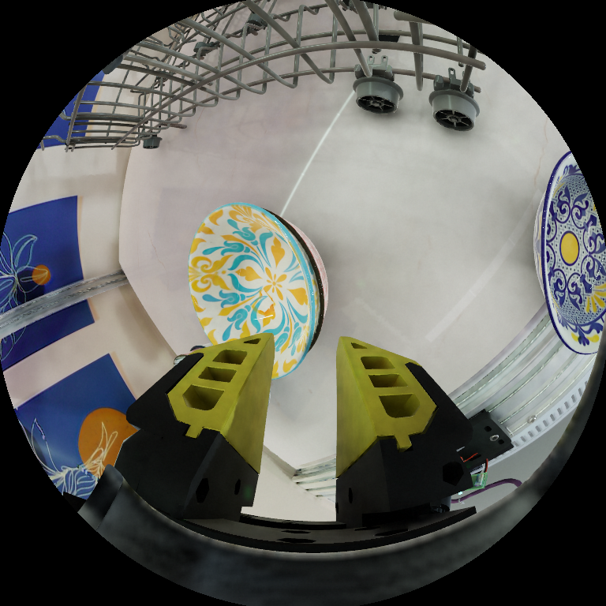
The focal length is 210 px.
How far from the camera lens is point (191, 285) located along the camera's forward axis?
6.38 inches

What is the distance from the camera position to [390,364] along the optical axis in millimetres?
69

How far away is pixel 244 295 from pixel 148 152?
0.37 m

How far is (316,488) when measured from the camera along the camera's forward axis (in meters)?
0.33

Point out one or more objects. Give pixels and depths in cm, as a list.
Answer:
- grey wire dish rack (372, 78): 7.3 cm

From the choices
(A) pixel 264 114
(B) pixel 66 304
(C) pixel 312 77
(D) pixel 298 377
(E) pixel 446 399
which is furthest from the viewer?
(B) pixel 66 304

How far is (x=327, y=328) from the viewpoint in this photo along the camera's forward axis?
0.628ft

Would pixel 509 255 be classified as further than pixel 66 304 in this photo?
No

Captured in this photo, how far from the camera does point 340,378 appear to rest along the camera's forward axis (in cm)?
8.4

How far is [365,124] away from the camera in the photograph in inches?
4.57

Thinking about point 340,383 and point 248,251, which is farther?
point 248,251

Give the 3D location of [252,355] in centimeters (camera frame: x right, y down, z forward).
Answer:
(-1.8, 1.8, 7.1)

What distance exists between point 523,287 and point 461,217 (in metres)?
0.07

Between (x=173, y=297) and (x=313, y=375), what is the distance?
270 mm

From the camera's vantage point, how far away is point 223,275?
6.91 inches

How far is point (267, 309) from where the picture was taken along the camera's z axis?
0.597 feet

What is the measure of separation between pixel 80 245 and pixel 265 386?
2.107 feet

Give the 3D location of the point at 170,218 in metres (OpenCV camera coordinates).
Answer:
(-0.199, -0.127, 0.260)
